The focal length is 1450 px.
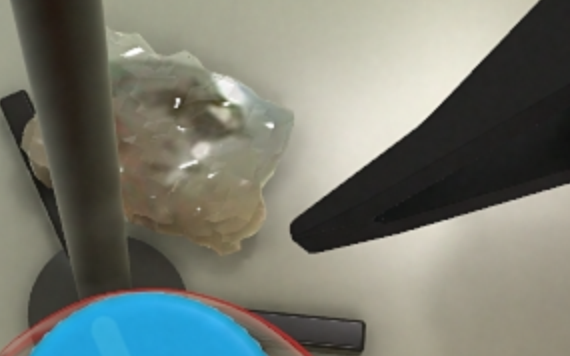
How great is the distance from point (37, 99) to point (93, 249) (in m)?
0.208

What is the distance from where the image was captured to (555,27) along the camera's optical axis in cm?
24.1

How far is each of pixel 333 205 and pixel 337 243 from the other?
0.017 metres

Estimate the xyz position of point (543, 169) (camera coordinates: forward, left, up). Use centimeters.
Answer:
(28.0, -4.8, 0.2)

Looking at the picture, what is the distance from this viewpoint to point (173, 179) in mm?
1065

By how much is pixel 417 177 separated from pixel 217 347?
0.376 feet

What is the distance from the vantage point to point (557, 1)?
0.792 feet

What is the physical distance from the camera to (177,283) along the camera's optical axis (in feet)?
3.510

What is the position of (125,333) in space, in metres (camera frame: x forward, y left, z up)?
(0.146, 0.016, -0.016)

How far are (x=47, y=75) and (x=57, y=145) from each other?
8.5 cm

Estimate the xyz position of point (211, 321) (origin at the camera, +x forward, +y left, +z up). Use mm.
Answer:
(147, 7, -15)

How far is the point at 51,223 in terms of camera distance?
1087mm

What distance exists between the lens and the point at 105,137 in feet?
2.319

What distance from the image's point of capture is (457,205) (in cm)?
27.8

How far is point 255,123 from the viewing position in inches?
42.73

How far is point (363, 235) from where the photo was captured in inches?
10.92
